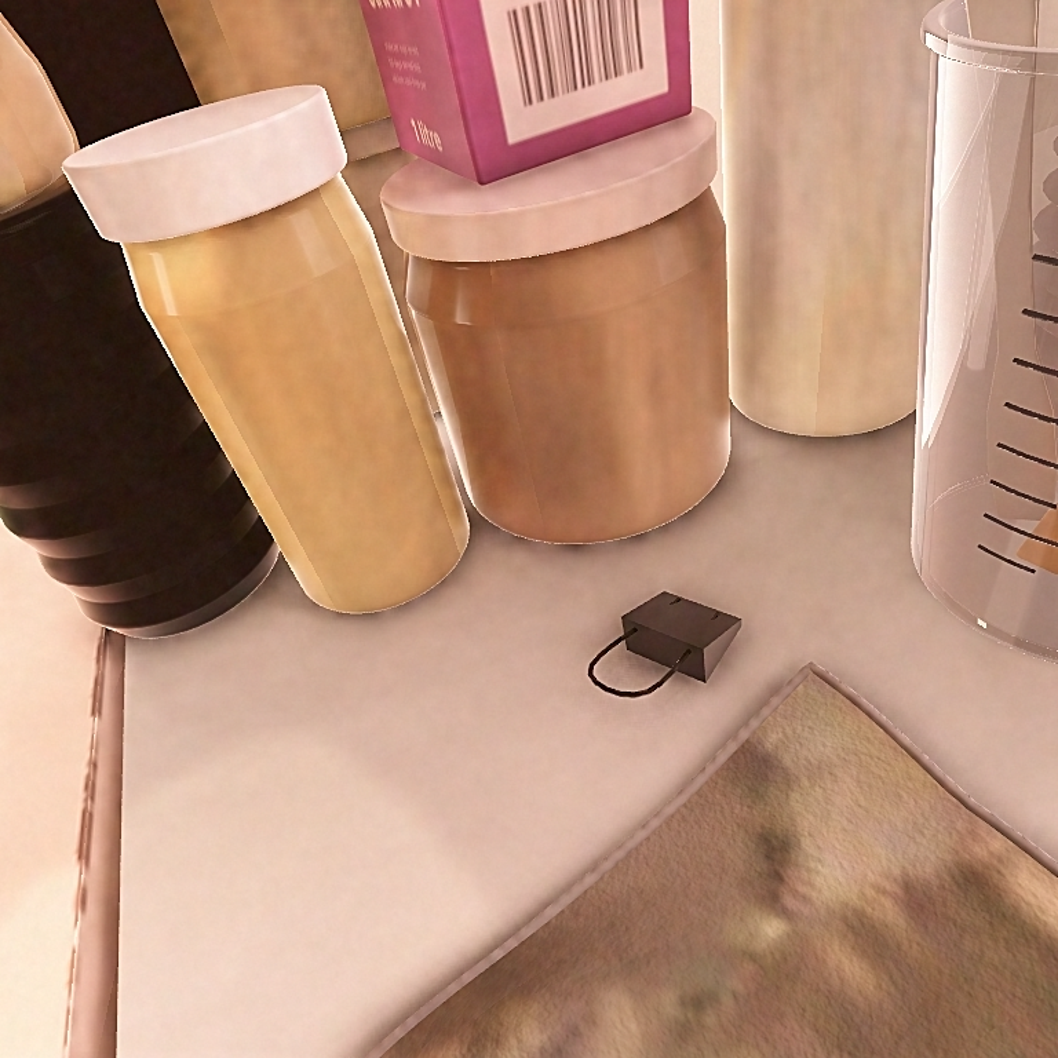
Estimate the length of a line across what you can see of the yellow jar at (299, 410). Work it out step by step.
True span ≈ 5.8 cm
Opposite edges: (216, 438), (418, 371)
Span in the image = √((418 - 216)² + (438 - 371)²) = 213 px
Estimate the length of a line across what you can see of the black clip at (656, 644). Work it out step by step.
True span ≈ 2.6 cm
Opposite edges: (622, 623), (709, 678)
Span in the image = √((709 - 622)² + (678 - 623)²) = 103 px
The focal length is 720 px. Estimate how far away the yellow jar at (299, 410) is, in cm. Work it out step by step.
Distance from the camera = focal length · true span / span in the image = 720 · 5.8 / 213 = 19.6 cm
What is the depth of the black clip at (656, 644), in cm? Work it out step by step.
Distance from the camera = focal length · true span / span in the image = 720 · 2.6 / 103 = 18.2 cm
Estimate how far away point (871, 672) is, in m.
0.181
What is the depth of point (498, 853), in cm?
16.5
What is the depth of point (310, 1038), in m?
0.144
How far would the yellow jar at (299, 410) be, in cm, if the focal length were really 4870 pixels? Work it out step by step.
Distance from the camera = focal length · true span / span in the image = 4870 · 5.8 / 213 = 132.6 cm
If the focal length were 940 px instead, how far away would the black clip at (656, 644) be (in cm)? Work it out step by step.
Distance from the camera = focal length · true span / span in the image = 940 · 2.6 / 103 = 23.7 cm
